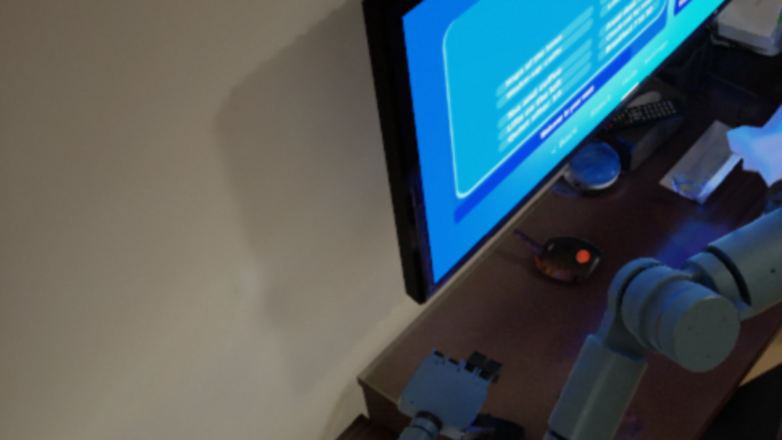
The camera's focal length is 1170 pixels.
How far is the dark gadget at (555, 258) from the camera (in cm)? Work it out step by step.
Real span ≈ 7.4 cm
Opposite edges: (554, 277), (558, 237)
Span in pixels = √((558 - 554)² + (277 - 237)²) = 40 px
Distance = focal length · real span / span in pixels = 1170 · 7.4 / 40 = 216.4 cm
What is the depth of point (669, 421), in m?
1.897
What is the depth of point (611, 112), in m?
1.980
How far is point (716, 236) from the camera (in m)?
2.154
